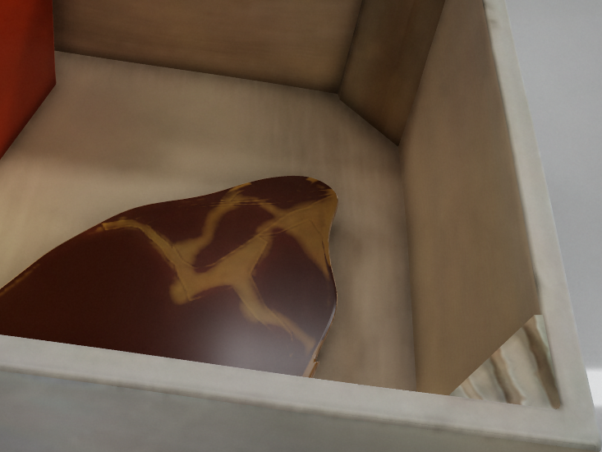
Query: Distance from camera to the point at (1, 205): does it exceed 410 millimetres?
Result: no
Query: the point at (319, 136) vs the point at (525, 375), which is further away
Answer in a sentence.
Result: The point at (319, 136) lies farther out.
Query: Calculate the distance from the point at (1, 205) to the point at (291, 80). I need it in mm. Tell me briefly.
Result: Around 77 millimetres.
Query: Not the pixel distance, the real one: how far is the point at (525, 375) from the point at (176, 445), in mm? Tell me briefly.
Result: Roughly 40 millimetres in a straight line.
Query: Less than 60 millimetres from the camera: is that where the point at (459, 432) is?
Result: no
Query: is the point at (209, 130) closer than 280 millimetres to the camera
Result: yes
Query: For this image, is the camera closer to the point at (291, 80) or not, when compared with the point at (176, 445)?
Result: no
